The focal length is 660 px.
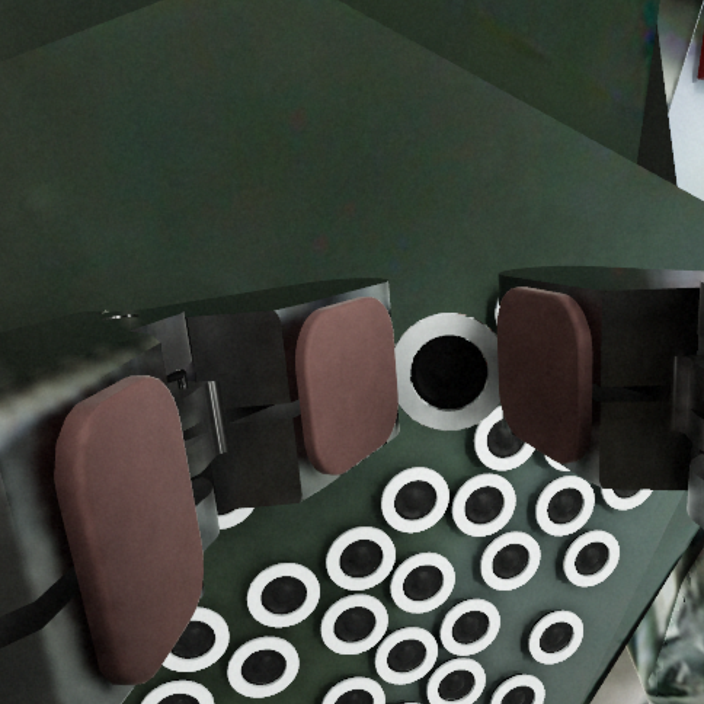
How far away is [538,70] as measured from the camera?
0.250m

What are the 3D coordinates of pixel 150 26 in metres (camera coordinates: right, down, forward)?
(-0.055, -0.090, 0.205)

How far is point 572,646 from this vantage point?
0.918 feet

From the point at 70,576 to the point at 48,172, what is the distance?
0.171 metres

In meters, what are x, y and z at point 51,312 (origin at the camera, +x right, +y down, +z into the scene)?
(-0.090, -0.011, 0.216)

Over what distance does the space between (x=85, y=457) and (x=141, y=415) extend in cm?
1.1

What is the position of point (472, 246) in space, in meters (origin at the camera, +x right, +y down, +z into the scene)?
(0.044, -0.036, 0.238)

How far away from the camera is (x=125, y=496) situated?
0.217ft

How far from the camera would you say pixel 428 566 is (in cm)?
25.7

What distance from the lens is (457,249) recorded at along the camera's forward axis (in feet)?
0.777

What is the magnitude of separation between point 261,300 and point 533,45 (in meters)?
0.182

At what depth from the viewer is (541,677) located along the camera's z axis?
28.9cm

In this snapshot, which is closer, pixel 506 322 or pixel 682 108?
pixel 506 322

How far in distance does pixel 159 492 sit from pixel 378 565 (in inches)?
7.65

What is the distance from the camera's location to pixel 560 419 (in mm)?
111

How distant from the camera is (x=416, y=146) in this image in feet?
0.744

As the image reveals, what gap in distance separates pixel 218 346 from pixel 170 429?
0.032 meters

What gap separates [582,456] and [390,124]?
0.148 metres

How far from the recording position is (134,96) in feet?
0.683
